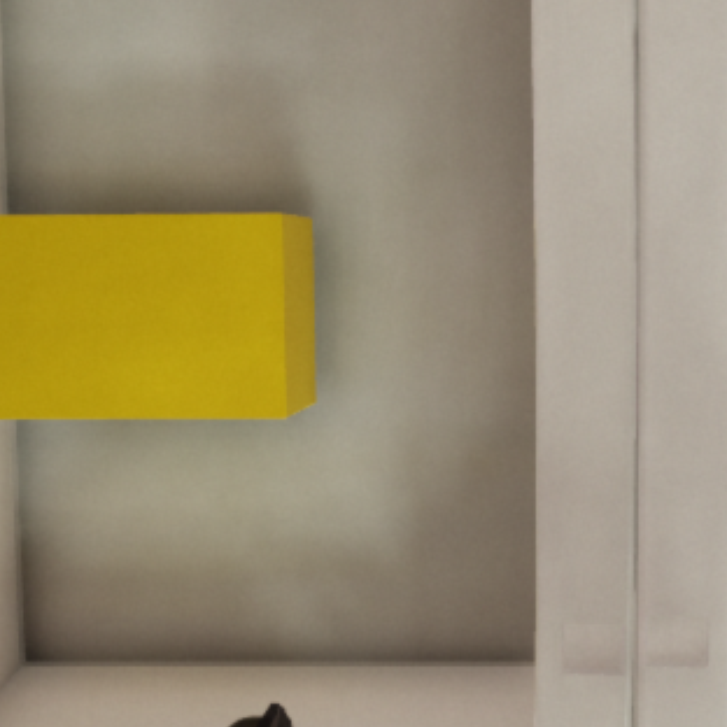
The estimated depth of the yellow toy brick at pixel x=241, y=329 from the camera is 188 mm.
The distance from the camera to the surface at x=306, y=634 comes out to 216 mm.
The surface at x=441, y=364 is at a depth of 207 mm.
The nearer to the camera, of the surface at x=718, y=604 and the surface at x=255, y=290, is the surface at x=718, y=604.
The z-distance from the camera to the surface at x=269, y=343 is 187 mm.
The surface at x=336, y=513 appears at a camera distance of 213 mm.
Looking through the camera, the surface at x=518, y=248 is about 202 mm away.
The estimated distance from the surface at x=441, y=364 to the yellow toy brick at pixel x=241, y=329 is 38 mm.
